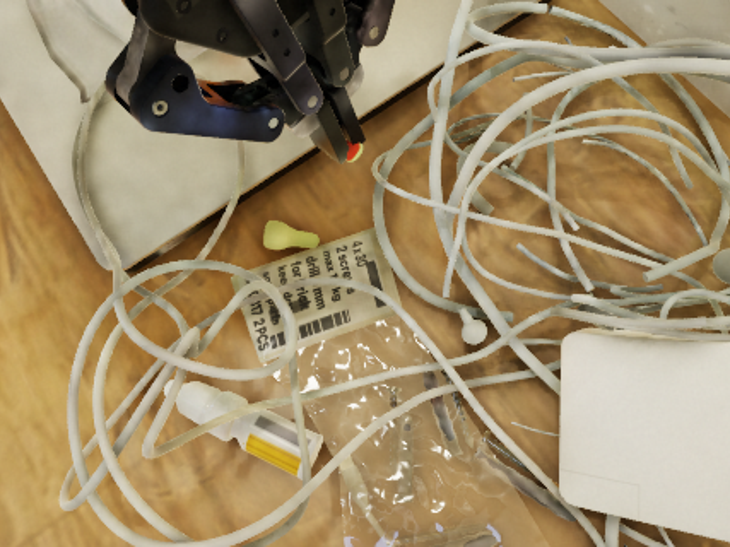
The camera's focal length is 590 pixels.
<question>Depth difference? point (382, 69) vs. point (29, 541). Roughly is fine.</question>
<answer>I'd say 2 inches.</answer>
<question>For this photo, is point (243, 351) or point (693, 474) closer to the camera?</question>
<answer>That's point (693, 474).</answer>
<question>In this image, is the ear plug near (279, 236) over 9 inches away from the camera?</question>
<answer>Yes</answer>
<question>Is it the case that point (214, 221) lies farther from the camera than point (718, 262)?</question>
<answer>Yes</answer>
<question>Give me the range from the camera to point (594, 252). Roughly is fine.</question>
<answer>Close to 12 inches.</answer>
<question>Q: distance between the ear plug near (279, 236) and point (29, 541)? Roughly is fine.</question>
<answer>~7 inches</answer>
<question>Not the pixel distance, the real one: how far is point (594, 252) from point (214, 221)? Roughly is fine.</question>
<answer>Around 8 inches.</answer>
